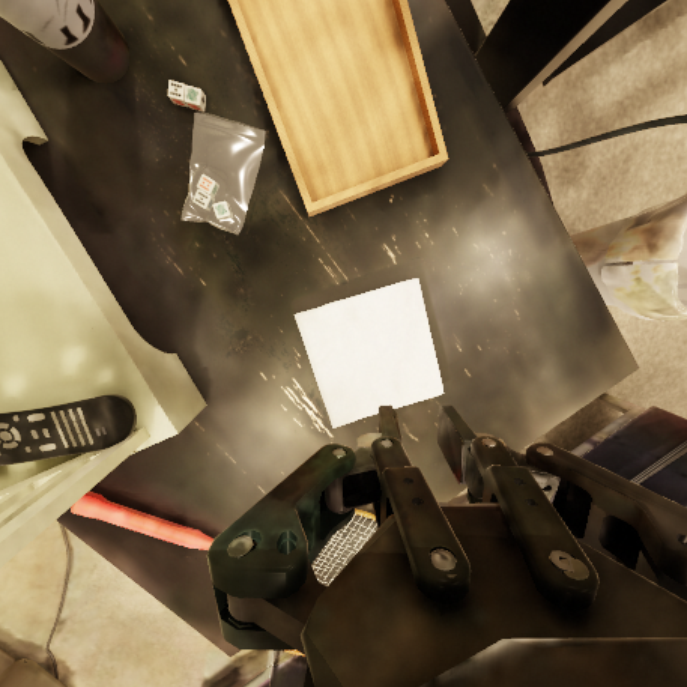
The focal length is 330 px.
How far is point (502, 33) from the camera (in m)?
0.490
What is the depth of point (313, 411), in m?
0.454
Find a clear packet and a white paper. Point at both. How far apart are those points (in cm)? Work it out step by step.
Clear packet: pixel (214, 196), depth: about 36.8 cm
White paper: pixel (358, 338), depth: about 43.3 cm
Offset in the image plane: about 22.6 cm
Depth offset = 43.3 - 36.8 = 6.5 cm
Distance = sqrt(offset in the image plane^2 + depth offset^2) = sqrt(22.6^2 + 6.5^2) = 23.5 cm
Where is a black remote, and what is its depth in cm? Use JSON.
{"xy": [14, 436], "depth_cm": 31.5}
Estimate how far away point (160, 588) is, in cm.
50.2
